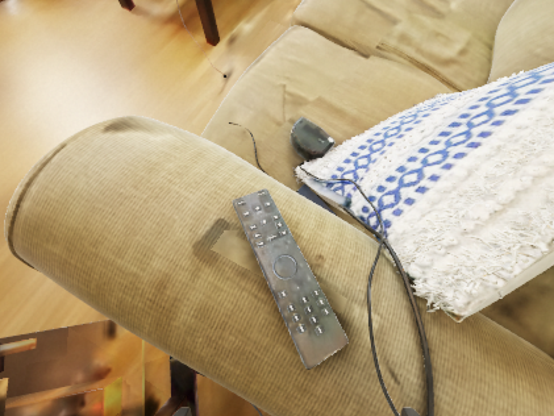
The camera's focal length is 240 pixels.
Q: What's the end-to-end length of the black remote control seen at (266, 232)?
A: It measures roughly 16.8 cm.
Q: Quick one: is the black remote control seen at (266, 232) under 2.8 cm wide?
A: No.
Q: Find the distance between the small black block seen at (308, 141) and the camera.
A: I'd estimate 48.5 cm.
